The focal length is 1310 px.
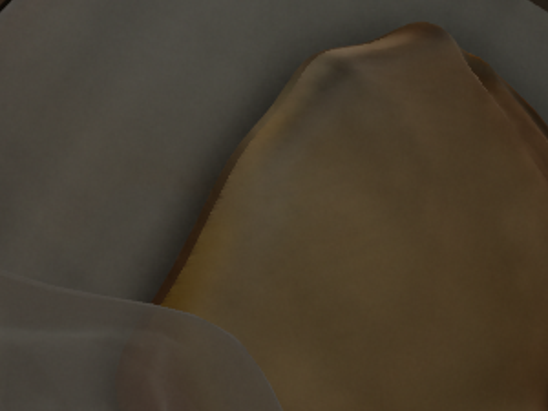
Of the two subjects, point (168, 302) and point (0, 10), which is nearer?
point (168, 302)

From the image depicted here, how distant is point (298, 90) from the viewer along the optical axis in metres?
0.275

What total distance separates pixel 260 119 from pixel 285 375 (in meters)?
0.063

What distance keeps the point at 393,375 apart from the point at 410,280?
0.020m

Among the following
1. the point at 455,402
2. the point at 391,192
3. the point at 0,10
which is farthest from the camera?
the point at 0,10

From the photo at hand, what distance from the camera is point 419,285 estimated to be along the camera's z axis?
0.803ft

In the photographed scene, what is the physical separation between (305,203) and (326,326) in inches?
1.08

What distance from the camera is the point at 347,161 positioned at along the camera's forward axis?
0.261m

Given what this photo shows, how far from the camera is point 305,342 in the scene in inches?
9.38

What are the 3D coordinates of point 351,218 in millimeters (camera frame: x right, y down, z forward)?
(15, 2, 253)

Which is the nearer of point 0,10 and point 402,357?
point 402,357

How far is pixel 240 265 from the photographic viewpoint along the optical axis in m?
0.249

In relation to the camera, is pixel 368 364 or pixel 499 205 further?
pixel 499 205

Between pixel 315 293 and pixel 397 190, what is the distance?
2.8 centimetres

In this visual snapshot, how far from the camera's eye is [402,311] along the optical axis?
0.242m

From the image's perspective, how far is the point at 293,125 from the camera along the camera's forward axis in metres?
0.269

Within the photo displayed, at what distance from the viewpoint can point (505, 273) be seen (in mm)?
252

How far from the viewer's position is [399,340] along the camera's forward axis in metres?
0.239

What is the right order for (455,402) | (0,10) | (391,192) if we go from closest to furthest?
(455,402), (391,192), (0,10)

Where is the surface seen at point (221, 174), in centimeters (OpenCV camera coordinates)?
(-1.1, -0.6, 26.5)

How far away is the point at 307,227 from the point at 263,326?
23 millimetres

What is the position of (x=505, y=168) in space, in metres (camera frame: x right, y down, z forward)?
(0.047, -0.007, 0.268)
